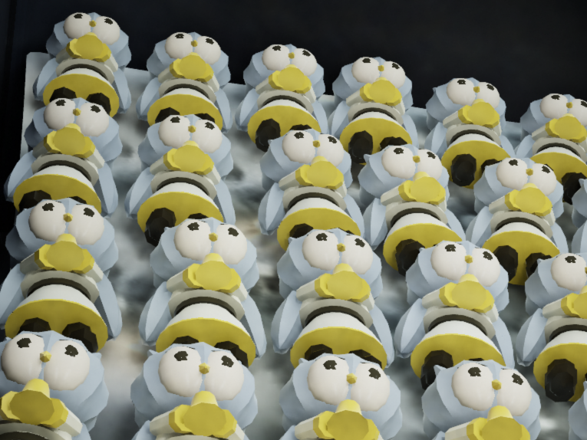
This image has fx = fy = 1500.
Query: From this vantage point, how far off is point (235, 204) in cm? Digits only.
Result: 48.0
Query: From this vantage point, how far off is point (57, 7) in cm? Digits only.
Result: 53.8
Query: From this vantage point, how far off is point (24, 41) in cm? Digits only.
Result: 54.2
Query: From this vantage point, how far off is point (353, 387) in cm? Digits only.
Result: 34.7
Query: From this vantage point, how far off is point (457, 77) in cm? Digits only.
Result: 56.7
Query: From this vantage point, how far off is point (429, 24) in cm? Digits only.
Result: 55.7
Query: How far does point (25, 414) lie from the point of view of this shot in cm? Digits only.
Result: 31.8
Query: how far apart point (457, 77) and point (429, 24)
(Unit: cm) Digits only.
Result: 2.4
